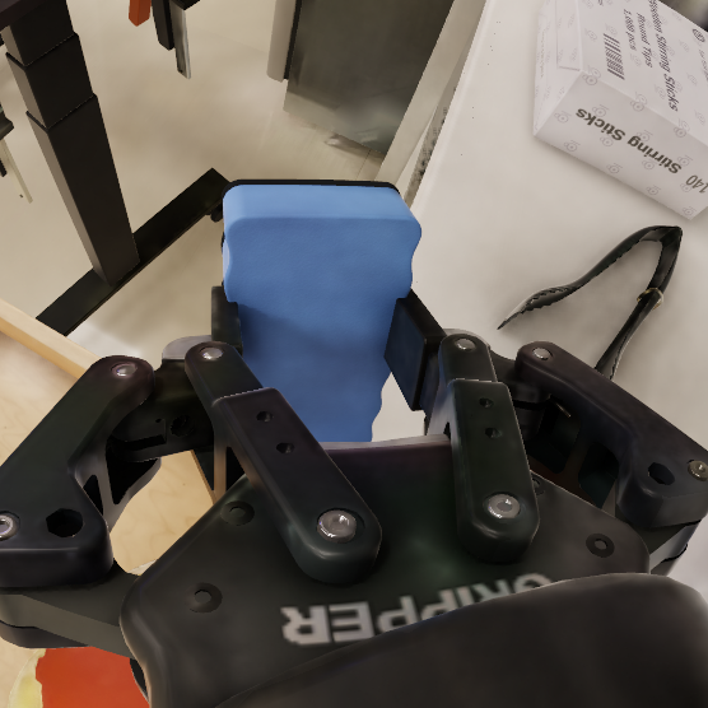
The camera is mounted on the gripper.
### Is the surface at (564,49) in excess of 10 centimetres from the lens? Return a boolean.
true

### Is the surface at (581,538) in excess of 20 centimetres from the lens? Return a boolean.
false

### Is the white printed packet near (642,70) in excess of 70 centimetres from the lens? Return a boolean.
false

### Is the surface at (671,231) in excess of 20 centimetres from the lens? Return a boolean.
true

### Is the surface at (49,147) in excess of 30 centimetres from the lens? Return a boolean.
true

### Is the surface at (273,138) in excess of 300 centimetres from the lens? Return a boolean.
false

